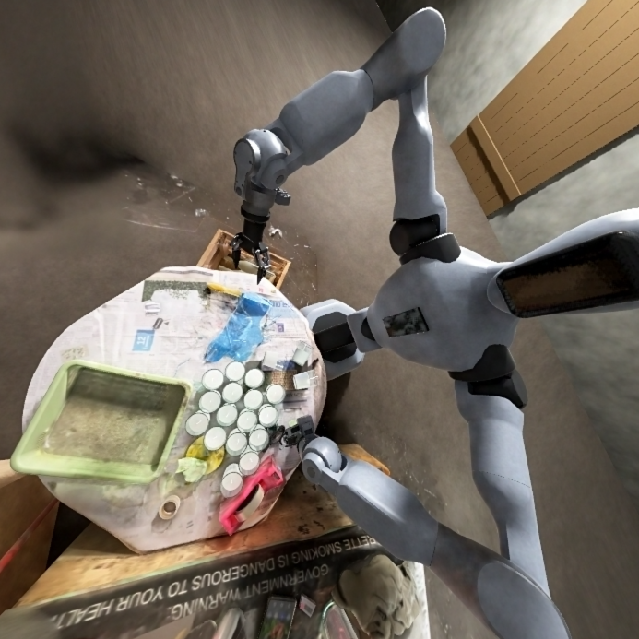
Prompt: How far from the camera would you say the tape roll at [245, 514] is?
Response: The distance between the lens and the tape roll at [245, 514] is 650 mm.

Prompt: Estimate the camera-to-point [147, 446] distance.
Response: Point [147, 446] appears at a camera distance of 684 mm.

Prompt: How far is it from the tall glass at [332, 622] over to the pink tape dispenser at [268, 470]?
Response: The straight-line distance between the tall glass at [332, 622] and the pink tape dispenser at [268, 470] is 364 mm.

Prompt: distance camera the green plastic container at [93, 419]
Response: Looking through the camera, the green plastic container at [93, 419] is about 648 mm away.

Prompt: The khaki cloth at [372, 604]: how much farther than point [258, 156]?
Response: The extra depth of the khaki cloth at [372, 604] over point [258, 156] is 248 mm.

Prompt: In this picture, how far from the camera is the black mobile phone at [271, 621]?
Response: From the lens, the black mobile phone at [271, 621] is about 570 mm away.

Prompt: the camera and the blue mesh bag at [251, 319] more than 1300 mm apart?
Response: No

